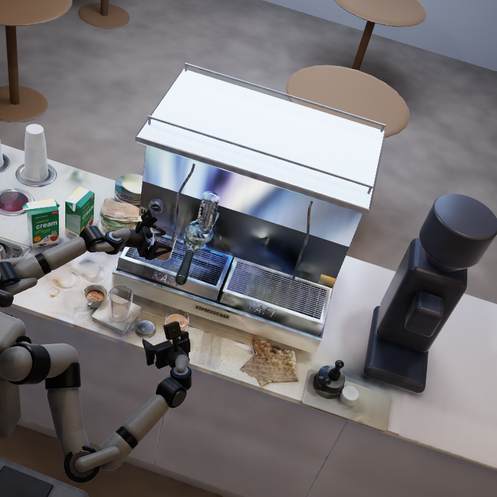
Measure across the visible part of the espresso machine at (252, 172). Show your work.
Real size: about 78.1 cm
Edges: (205, 318), (279, 91)
Apparent size = sqrt((279 - 205)^2 + (318 - 91)^2) = 239 px
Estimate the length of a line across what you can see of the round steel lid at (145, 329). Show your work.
Real size: about 6.9 cm
Edges: (134, 329), (155, 329)
Apparent size = 155 - 134 = 21 px
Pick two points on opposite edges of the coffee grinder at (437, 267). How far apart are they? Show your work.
Real size: about 66.0 cm
Edges: (384, 382), (470, 196)
Apparent size = sqrt((470 - 384)^2 + (382 - 196)^2) = 205 px
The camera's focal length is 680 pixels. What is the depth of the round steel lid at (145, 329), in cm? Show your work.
Distance from the camera = focal length * real size / apparent size = 680 * 6.9 / 21 = 223.4 cm
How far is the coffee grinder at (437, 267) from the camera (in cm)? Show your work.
Distance from the camera = focal length * real size / apparent size = 680 * 66.0 / 205 = 218.9 cm
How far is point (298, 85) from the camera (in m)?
3.726
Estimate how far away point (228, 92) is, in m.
2.216
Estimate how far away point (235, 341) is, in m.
2.269
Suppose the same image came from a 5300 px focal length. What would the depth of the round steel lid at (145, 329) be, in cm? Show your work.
Distance from the camera = focal length * real size / apparent size = 5300 * 6.9 / 21 = 1741.4 cm
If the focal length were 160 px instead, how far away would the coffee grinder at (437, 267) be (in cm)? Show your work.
Distance from the camera = focal length * real size / apparent size = 160 * 66.0 / 205 = 51.5 cm
